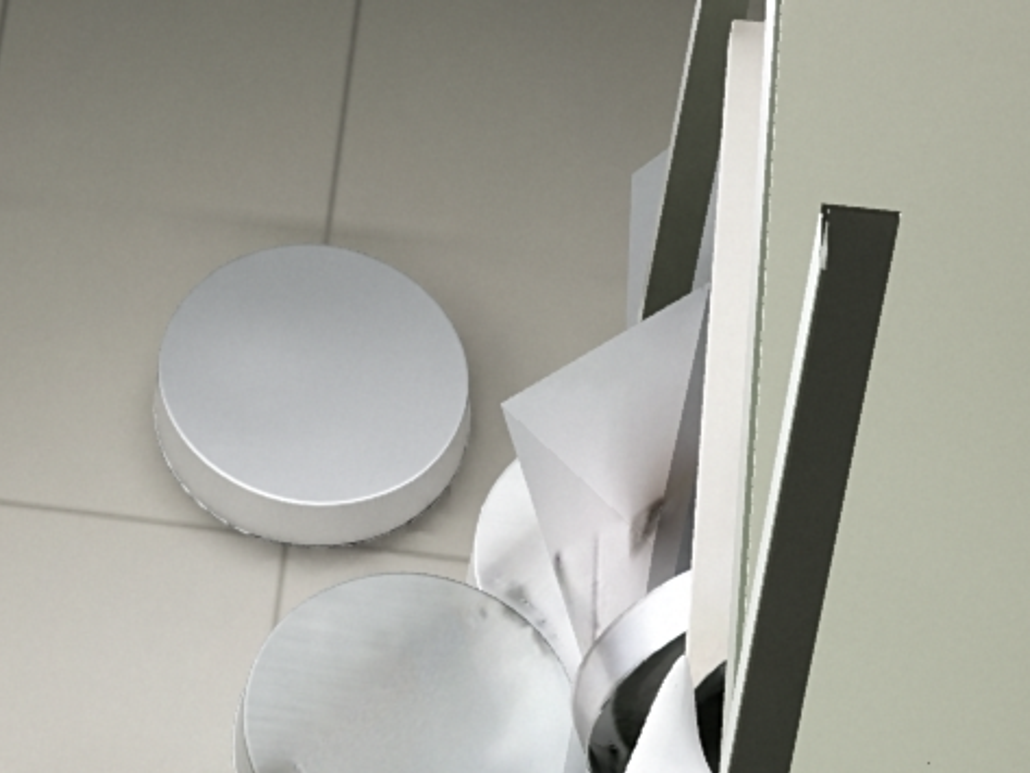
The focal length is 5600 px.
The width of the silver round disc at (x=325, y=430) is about 0.9 feet.
